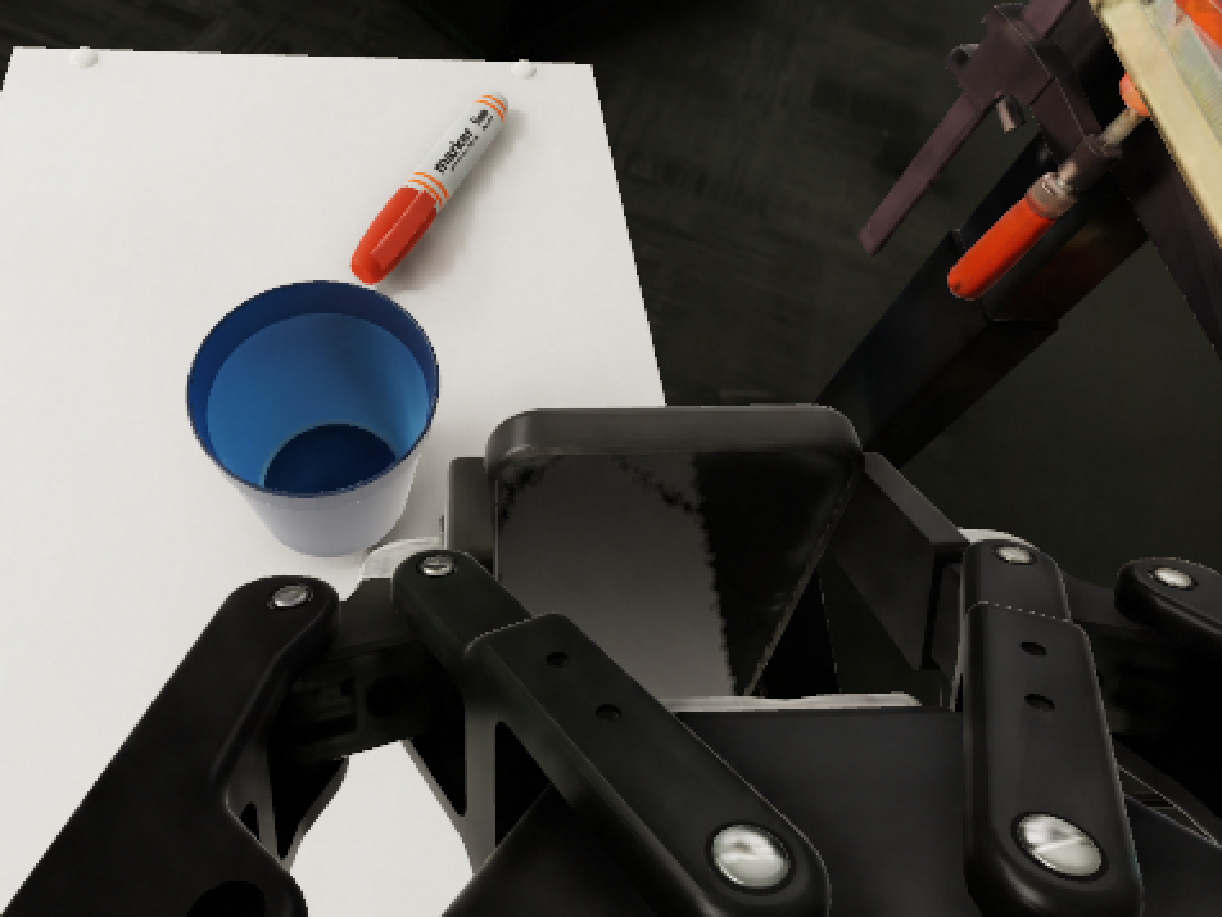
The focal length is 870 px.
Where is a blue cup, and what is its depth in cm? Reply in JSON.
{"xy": [270, 394], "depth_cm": 31.4}
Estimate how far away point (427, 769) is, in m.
0.111
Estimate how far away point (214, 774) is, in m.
0.080
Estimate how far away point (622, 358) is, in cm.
38.8
